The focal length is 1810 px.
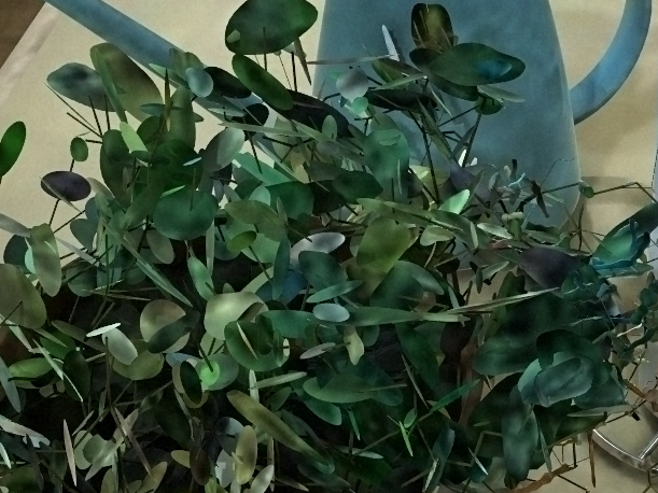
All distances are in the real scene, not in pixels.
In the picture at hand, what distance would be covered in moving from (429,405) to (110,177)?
19.6 centimetres

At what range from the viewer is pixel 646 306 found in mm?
559

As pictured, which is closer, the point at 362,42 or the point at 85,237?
the point at 85,237

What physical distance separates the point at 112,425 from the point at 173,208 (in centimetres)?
7.8

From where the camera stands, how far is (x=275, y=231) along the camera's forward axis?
633mm

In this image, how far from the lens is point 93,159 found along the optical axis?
1.039 meters

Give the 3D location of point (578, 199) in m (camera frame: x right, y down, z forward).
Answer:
(0.136, -0.026, 0.983)

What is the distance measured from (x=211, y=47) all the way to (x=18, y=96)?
0.403 feet

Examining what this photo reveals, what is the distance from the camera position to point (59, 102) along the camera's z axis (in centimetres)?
108.9

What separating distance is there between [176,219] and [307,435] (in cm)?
8.8

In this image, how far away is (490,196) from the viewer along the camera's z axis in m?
0.658

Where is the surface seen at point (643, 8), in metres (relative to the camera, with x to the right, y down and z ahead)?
(0.167, -0.127, 0.953)

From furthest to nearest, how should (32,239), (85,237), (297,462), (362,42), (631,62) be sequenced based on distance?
(631,62), (362,42), (85,237), (297,462), (32,239)

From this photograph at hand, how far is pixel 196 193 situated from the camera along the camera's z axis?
627 mm

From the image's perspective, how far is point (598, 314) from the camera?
0.589 metres

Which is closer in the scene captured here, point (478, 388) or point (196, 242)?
point (478, 388)

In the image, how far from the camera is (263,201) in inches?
25.04
